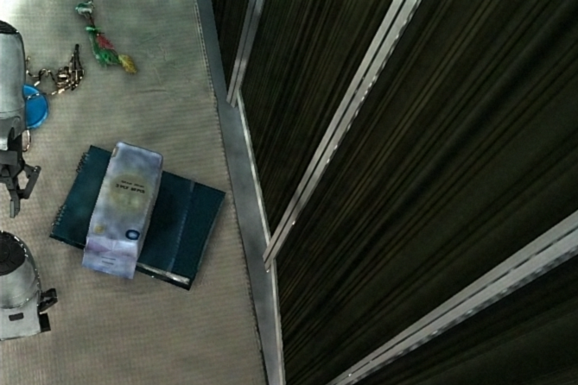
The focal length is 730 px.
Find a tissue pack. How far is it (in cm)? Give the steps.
Pixel: (123, 195)
Edge pixels: (105, 271), (141, 147)
Size in the image = sqrt((141 - 105)^2 + (271 - 147)^2) = 129 px
True size: about 24.7 cm
Depth = focal length * true size / size in the image = 730 * 24.7 / 129 = 139.8 cm
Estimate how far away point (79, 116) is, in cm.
153.8
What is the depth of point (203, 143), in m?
1.59
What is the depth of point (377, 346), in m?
1.35
